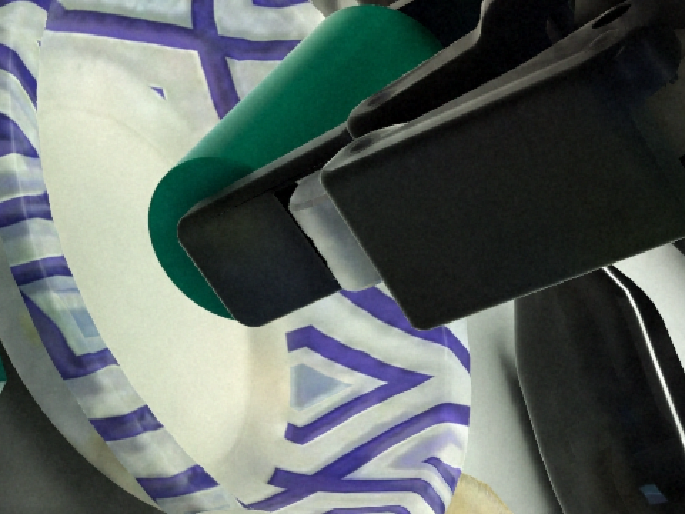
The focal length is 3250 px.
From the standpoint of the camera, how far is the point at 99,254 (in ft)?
2.21

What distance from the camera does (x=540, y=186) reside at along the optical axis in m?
0.43

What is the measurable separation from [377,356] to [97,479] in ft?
0.27

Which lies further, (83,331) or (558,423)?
(558,423)

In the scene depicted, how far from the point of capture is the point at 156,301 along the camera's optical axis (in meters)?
0.68

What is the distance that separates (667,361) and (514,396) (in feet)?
0.14

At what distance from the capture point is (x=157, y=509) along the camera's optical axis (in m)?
0.66

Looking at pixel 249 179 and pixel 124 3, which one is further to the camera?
pixel 124 3

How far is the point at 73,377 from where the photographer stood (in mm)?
598

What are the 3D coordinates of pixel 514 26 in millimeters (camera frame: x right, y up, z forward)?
(24, 33, 462)

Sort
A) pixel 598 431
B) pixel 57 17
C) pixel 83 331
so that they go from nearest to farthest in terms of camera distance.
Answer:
pixel 83 331
pixel 57 17
pixel 598 431

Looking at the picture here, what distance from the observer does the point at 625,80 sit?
0.42 meters

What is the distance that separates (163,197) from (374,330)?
0.21m

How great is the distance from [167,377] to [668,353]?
153 millimetres

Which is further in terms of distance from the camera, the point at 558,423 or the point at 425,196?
the point at 558,423

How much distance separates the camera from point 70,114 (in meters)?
0.68

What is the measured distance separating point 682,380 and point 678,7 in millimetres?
344

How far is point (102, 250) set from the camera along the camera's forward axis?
67.4cm

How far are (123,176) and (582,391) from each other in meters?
0.15

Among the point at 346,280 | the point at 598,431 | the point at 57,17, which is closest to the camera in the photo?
the point at 346,280

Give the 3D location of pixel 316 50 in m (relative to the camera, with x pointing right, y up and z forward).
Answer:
(-0.004, 0.034, 0.531)

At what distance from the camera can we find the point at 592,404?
2.550 ft

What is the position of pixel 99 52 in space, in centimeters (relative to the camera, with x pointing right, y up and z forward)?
(-5.2, 4.3, 68.9)
